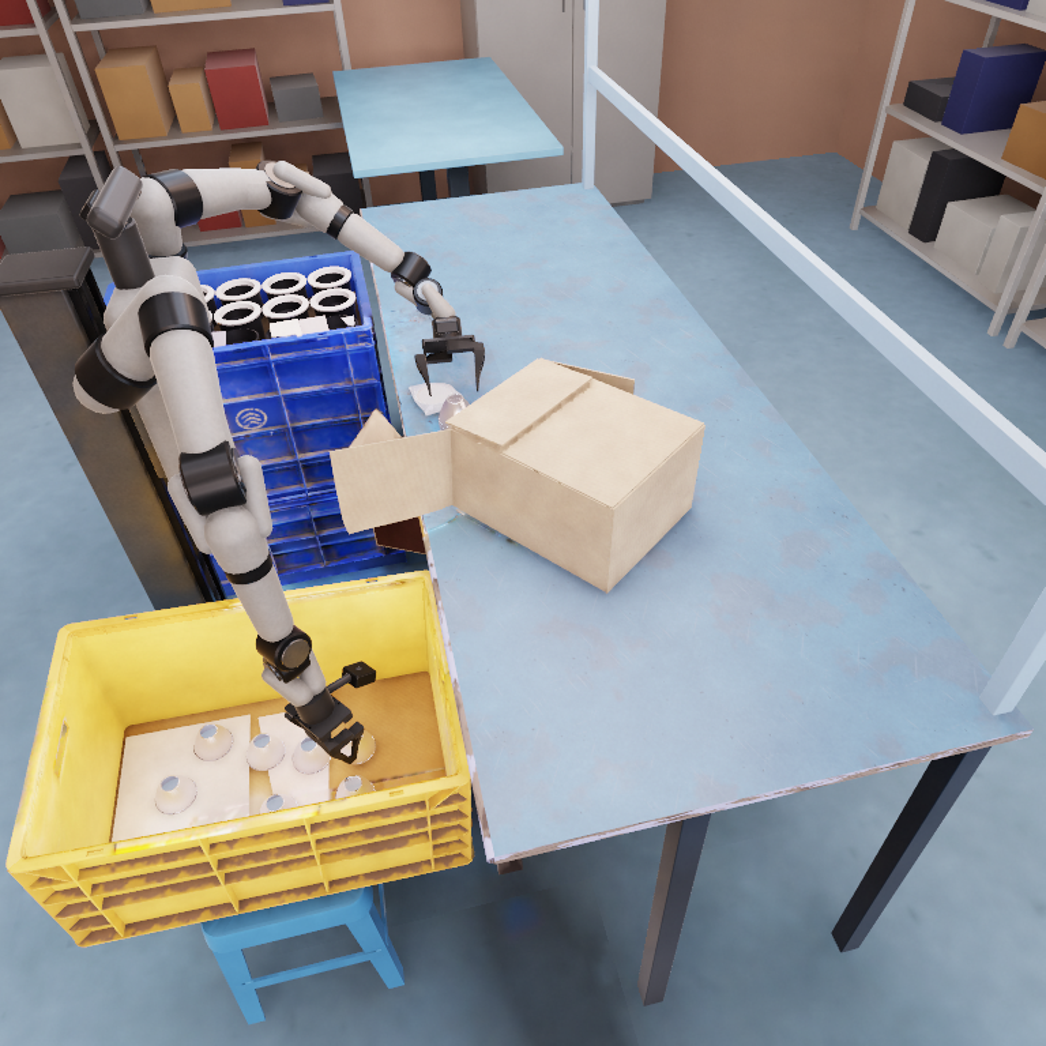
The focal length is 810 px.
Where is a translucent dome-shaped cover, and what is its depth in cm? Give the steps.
Pixel: (206, 742)
Endpoints: (204, 761), (221, 726)
Size in pixels = √((221 - 204)² + (761 - 726)²) = 39 px
True size ≈ 6.9 cm
Depth = focal length · true size / size in pixels = 810 · 6.9 / 39 = 143.3 cm
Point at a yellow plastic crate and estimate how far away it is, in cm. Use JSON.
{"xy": [162, 678], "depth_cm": 146.7}
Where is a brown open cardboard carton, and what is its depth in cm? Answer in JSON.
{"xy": [512, 471], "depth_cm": 124.4}
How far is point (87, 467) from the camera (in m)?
1.384
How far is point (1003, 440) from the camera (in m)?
0.973
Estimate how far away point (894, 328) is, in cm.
115.2
